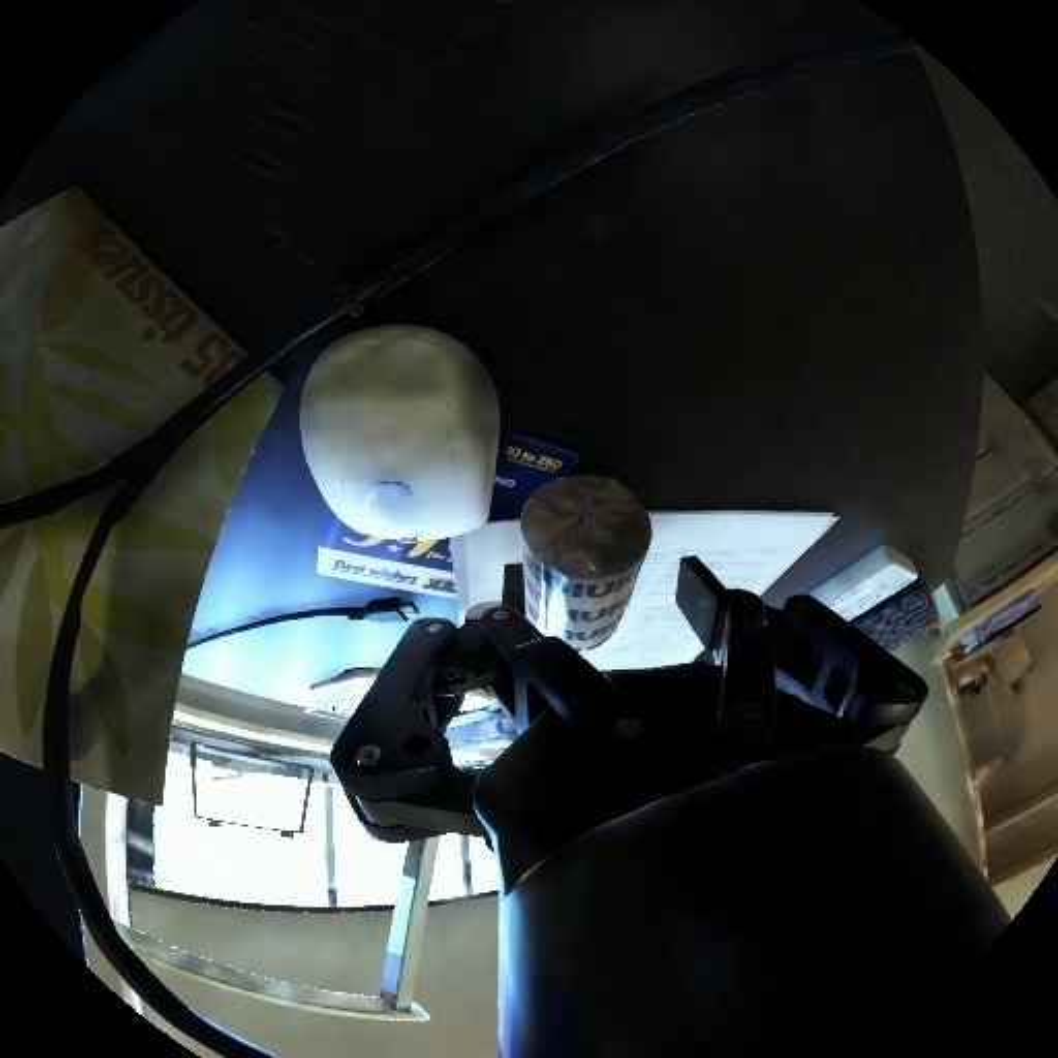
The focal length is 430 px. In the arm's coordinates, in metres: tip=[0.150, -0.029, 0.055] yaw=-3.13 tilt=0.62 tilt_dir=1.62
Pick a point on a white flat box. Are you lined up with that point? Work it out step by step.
White flat box: pixel (844, 592)
Where the gripper would land if lowered vertically: (589, 511)
Error right in the image ≈ 0.226 m
Error up in the image ≈ -0.109 m
Image right, in the arm's axes = (cos(yaw), sin(yaw)) = (cos(-3.13), sin(-3.13)) = (-1.000, -0.012)
Image up, in the arm's axes = (-sin(yaw), cos(yaw)) = (0.012, -1.000)
Move = error right × image right + error up × image up = 0.226 × (-1.000, -0.012) + (-0.109) × (0.012, -1.000) = (-0.227, 0.106) m
New position = tip + move = (0.150, -0.029) + (-0.227, 0.106) = (-0.077, 0.077) m
Length of the move = √((-0.227)² + 0.106²) = 0.251 m
Lined up (within 0.02 m)? 0.251 ≥ 0.02, so no
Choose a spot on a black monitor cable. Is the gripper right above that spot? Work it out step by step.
Black monitor cable: pixel (408, 608)
Where the gripper would land if lowered vertically: (589, 511)
Error right in the image ≈ -0.103 m
Error up in the image ≈ -0.082 m
Image right, in the arm's axes = (cos(yaw), sin(yaw)) = (cos(-3.13), sin(-3.13)) = (-1.000, -0.012)
Image up, in the arm's axes = (-sin(yaw), cos(yaw)) = (0.012, -1.000)
Move = error right × image right + error up × image up = -0.103 × (-1.000, -0.012) + (-0.082) × (0.012, -1.000) = (0.102, 0.083) m
New position = tip + move = (0.150, -0.029) + (0.102, 0.083) = (0.252, 0.054) m
Length of the move = √(0.102² + 0.083²) = 0.132 m
Lined up (within 0.02 m)? 0.132 ≥ 0.02, so no
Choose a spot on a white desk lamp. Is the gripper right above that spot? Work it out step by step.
White desk lamp: pixel (416, 852)
Where the gripper would land if lowered vertically: (589, 511)
Error right in the image ≈ -0.168 m
Error up in the image ≈ -0.349 m
Image right, in the arm's axes = (cos(yaw), sin(yaw)) = (cos(-3.13), sin(-3.13)) = (-1.000, -0.012)
Image up, in the arm's axes = (-sin(yaw), cos(yaw)) = (0.012, -1.000)
Move = error right × image right + error up × image up = -0.168 × (-1.000, -0.012) + (-0.349) × (0.012, -1.000) = (0.164, 0.351) m
New position = tip + move = (0.150, -0.029) + (0.164, 0.351) = (0.314, 0.322) m
Length of the move = √(0.164² + 0.351²) = 0.387 m
Lined up (within 0.02 m)? 0.387 ≥ 0.02, so no
